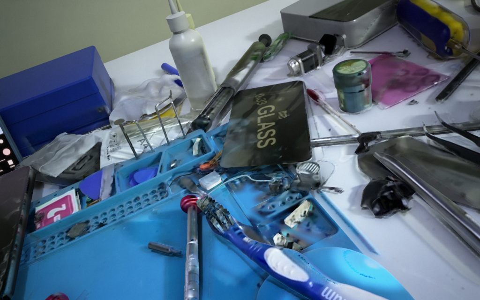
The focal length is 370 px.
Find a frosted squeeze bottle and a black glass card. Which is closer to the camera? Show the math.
Frosted squeeze bottle: pixel (189, 55), depth ~ 37.0 cm
Black glass card: pixel (264, 130), depth ~ 32.7 cm
Comparison: 32.7 < 37.0
Closer: black glass card
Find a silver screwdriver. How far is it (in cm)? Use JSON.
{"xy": [190, 263], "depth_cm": 22.4}
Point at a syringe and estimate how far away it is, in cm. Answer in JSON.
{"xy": [243, 66], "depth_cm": 42.9}
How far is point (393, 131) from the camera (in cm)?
28.7
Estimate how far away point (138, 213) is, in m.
0.290
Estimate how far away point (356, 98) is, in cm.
31.9
